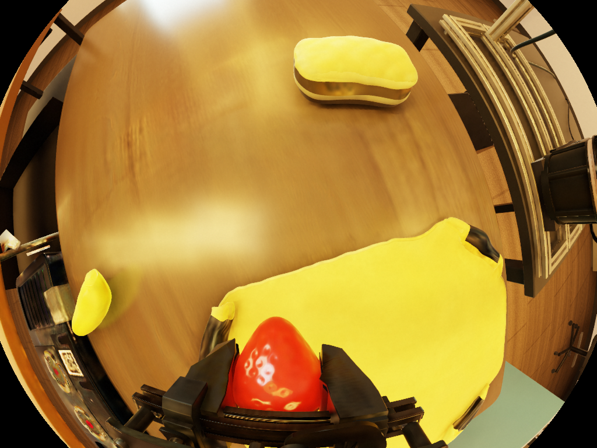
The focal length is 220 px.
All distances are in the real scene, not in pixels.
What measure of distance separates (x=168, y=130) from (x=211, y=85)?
0.05 m

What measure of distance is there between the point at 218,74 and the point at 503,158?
335 millimetres

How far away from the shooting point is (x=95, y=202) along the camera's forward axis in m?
0.15

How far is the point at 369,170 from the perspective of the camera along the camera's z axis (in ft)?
0.49

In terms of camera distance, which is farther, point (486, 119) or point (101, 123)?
point (486, 119)

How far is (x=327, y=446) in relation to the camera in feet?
0.14

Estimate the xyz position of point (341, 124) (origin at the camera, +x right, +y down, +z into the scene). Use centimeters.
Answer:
(3.2, -7.4, 15.1)

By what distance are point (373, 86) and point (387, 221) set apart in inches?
3.77

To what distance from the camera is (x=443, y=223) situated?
14.3 centimetres

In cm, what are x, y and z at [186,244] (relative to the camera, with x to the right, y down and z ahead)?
(-8.3, 1.5, 14.9)

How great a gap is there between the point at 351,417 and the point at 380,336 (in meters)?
0.12

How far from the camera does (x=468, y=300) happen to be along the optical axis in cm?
14.3

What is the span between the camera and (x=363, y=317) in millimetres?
144

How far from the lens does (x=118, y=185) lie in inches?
5.93

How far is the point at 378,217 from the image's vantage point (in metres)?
0.15

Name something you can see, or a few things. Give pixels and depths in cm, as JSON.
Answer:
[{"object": "yellow banana", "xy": [92, 287], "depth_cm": 11.4}, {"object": "toy cake slice", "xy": [318, 72], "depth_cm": 11.8}]

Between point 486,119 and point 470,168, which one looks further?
point 486,119

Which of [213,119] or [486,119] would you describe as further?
[486,119]
